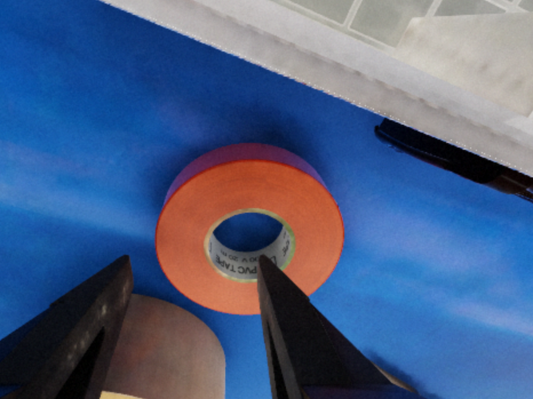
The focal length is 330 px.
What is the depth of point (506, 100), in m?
0.062
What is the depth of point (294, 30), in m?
0.038
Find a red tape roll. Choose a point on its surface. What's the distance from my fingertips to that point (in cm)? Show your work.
Where the fingertips would meet: at (194, 271), depth ≈ 12.2 cm
Red tape roll: at (189, 207), depth ≈ 11.9 cm
Ahead = object depth - fingertip depth = 11.9 - 12.2 = -0.3 cm
Right of the fingertips ≈ -0.2 cm
Down from the fingertips ≈ -2.4 cm
Distance = √(ahead² + right² + down²) = √((-0.3)² + (-0.2)² + (-2.4)²) = 2.4 cm
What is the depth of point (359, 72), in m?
0.041
